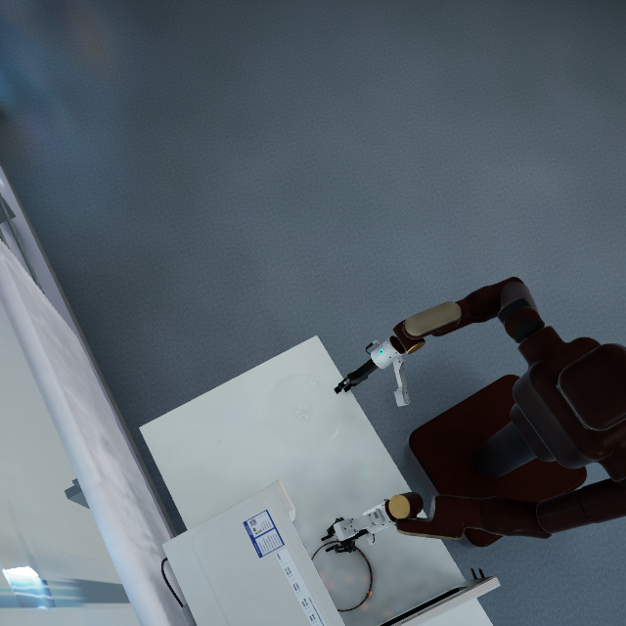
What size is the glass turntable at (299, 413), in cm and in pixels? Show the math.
Physical size: about 24.4 cm
Opposite edges: (262, 413), (344, 413)
Size in the image = 344 - 262 = 82 px
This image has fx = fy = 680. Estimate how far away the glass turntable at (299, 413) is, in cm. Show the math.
Distance = focal length * physical size / size in the image = 680 * 24.4 / 82 = 202.3 cm
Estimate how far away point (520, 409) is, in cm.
174.1
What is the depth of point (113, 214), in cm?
315.0
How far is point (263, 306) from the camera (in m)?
2.989
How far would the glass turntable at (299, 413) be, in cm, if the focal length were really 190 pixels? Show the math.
Distance = focal length * physical size / size in the image = 190 * 24.4 / 82 = 56.5 cm
